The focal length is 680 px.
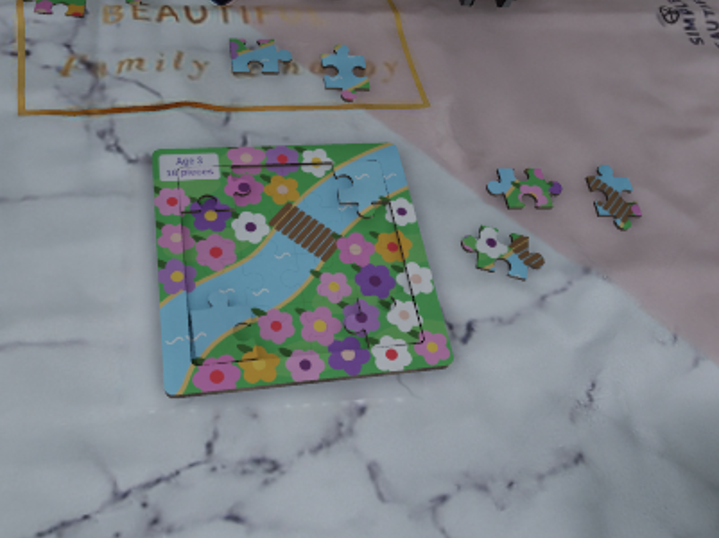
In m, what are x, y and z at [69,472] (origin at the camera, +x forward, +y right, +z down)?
(0.301, -0.129, 0.091)

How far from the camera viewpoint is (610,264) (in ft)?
1.356

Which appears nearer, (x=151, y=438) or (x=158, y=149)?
(x=151, y=438)

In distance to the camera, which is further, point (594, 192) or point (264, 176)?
point (594, 192)

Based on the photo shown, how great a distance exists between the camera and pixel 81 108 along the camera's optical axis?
0.400m

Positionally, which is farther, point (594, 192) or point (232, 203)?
point (594, 192)

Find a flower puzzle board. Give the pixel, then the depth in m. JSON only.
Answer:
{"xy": [277, 259], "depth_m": 0.372}

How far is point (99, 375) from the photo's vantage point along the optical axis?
32.6cm

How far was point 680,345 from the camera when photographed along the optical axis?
39.6 cm

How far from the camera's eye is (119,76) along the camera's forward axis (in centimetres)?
41.4

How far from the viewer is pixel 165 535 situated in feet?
0.978

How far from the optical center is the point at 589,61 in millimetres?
506

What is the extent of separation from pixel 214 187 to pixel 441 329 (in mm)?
150

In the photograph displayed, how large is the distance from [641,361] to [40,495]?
0.313 m

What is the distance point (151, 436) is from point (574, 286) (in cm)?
25.0

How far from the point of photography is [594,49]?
51.5cm

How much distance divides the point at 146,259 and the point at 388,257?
0.436ft

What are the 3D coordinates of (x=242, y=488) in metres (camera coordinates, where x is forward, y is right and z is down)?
(0.314, -0.054, 0.101)
